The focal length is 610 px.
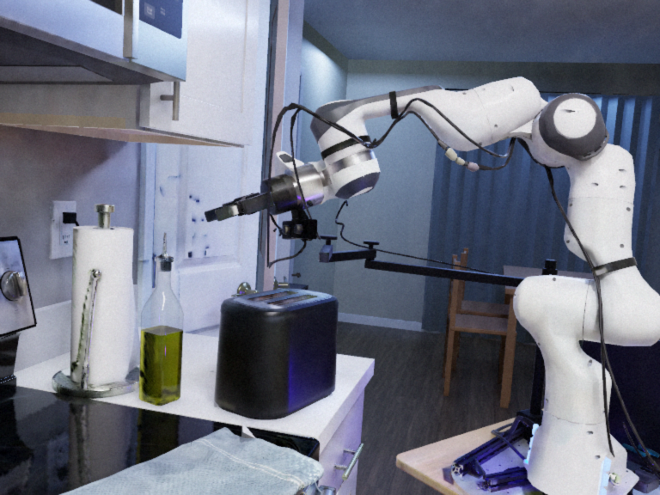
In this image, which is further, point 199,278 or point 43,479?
point 199,278

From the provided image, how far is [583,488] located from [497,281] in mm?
509

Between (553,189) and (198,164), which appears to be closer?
(553,189)

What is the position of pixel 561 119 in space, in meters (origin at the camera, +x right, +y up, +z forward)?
(0.391, 0.217, 1.036)

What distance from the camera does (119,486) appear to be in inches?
31.12

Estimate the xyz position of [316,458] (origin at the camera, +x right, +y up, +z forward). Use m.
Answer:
(-0.021, -0.330, 0.960)

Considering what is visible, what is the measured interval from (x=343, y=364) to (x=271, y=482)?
22.80 inches

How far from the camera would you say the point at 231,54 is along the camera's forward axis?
4.315 ft

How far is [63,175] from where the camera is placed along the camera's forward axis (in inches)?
52.07

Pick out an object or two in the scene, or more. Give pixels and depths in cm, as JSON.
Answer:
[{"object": "olive oil bottle", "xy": [165, 313], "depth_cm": 106.0}, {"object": "paper towel holder", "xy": [100, 390], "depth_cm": 109.4}, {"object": "black toaster", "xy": [255, 383], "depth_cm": 103.4}]

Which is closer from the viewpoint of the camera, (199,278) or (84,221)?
(84,221)

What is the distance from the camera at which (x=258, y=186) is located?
2.033 m

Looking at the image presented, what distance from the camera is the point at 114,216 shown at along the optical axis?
1.516m

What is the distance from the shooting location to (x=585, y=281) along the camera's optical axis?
1.091m

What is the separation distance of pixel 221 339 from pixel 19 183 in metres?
0.522

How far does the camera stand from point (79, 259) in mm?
1101

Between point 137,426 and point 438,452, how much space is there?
68.7 cm

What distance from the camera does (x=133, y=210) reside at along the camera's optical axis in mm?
1594
